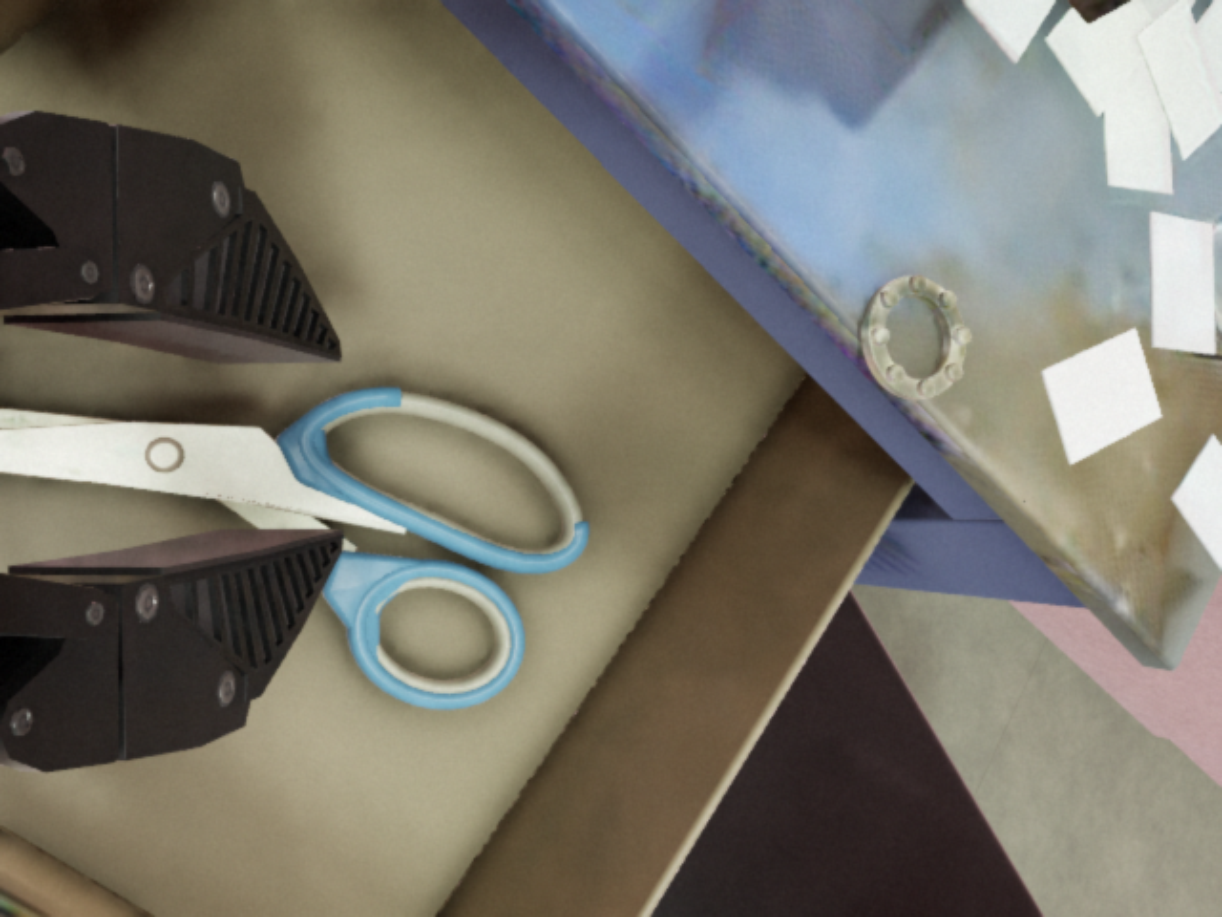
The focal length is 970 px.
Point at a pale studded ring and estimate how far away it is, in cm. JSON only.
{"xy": [877, 318], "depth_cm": 16.0}
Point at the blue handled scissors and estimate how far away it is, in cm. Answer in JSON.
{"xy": [254, 469], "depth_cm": 23.7}
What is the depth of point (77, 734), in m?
0.121
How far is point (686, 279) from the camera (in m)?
0.297
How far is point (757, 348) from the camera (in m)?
0.307
